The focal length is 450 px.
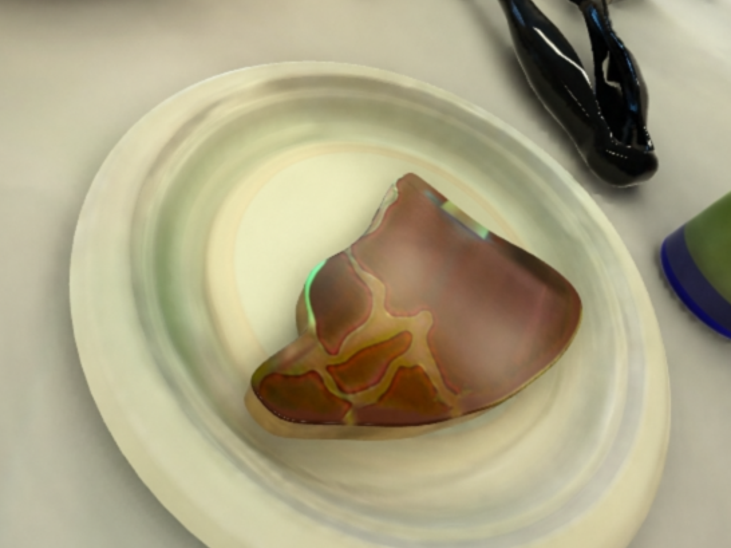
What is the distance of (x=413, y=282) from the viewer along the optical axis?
0.110 metres

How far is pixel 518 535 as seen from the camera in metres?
0.087

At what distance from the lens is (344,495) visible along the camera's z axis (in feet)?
0.291

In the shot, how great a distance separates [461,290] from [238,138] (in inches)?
2.96

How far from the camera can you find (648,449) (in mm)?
103

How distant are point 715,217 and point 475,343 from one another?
11.3 cm

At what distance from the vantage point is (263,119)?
0.133 m

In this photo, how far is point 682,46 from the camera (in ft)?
1.159

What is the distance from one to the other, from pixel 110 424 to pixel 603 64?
286mm

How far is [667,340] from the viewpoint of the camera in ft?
0.499

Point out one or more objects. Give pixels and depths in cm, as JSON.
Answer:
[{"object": "toy steak", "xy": [410, 362], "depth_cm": 9.8}]

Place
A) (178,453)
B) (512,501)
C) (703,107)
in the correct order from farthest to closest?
(703,107) > (512,501) > (178,453)

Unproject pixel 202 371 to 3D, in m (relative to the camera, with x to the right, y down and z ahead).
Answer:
(-0.032, 0.019, 0.093)

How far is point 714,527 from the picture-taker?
4.70 inches

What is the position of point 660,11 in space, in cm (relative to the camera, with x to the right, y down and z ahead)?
(27.2, -24.2, 39.3)

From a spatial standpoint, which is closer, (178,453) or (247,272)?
(178,453)

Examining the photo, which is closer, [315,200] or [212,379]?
[212,379]

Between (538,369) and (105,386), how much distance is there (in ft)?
0.296
